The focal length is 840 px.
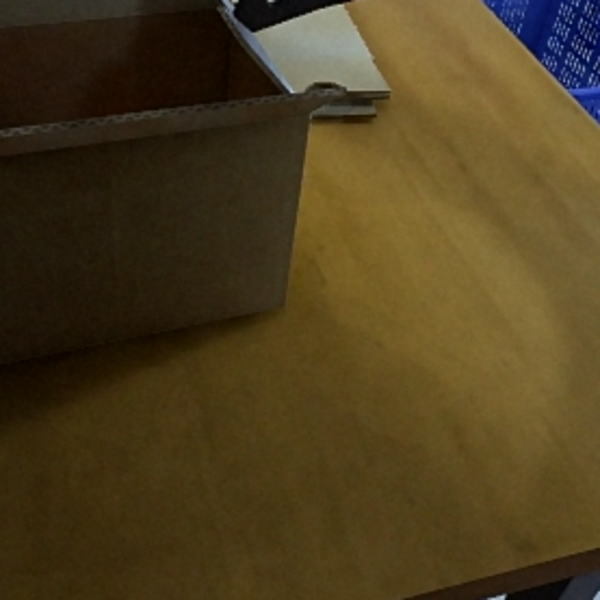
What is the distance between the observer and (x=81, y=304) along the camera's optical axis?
15.80 inches

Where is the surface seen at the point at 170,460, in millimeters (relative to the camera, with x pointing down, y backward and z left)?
(71, -392, 60)

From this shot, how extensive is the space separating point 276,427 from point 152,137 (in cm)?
15.2

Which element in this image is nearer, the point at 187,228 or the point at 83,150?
the point at 83,150

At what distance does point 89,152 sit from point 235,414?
147 millimetres

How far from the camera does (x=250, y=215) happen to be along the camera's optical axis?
1.302 feet

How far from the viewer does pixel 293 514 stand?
15.04 inches

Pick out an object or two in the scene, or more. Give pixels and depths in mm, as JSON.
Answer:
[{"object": "cardboard box", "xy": [48, 200], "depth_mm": 348}]

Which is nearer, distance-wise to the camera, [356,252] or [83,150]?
[83,150]

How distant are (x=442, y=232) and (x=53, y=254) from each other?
0.24 meters

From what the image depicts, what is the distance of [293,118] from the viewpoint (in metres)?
0.36

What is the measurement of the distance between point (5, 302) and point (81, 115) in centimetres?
11.6

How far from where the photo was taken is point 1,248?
358 millimetres

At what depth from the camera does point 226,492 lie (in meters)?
0.39

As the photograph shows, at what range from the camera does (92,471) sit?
1.259 feet

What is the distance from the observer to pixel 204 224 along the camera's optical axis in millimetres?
391

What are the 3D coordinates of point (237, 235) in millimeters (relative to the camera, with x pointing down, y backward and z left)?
(-32, -404, 31)

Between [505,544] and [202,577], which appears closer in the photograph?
[202,577]
